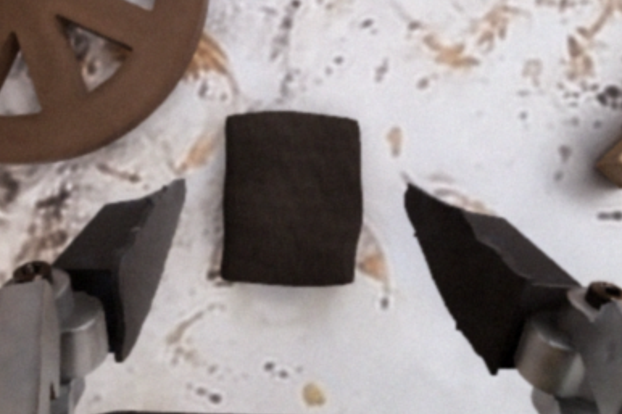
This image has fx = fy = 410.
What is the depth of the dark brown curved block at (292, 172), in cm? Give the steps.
Physical size ≈ 5.7 cm
Endpoints: (290, 286), (294, 111)
Size in the image = √((294 - 290)² + (286 - 111)²) = 175 px
Distance from the camera = focal length · physical size / size in the image = 410 · 5.7 / 175 = 13.4 cm
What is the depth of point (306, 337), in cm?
13.6
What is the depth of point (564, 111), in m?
0.141
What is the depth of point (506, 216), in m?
0.138
